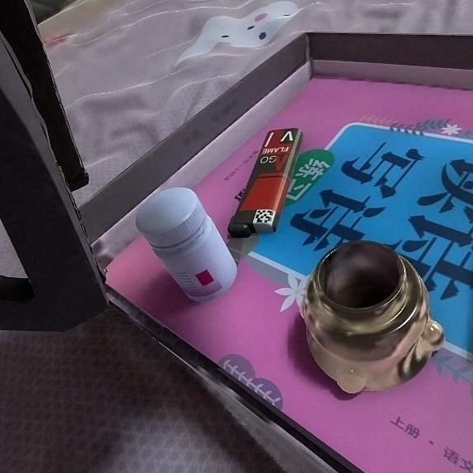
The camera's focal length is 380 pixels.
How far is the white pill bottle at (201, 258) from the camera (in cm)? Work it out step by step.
Physical size ≈ 2.6 cm
Endpoints: (172, 276), (225, 245)
Size in pixels = √((225 - 172)² + (276 - 245)²) = 61 px
Distance from the camera = focal length × physical size / size in pixels = 380 × 2.6 / 61 = 16.2 cm
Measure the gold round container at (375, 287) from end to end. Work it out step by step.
Physical size ≈ 4.9 cm
Endpoints: (337, 245), (396, 386)
Size in pixels = √((396 - 337)² + (386 - 245)²) = 153 px
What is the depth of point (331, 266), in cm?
12.8
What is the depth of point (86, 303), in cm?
7.8
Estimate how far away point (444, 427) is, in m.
0.113
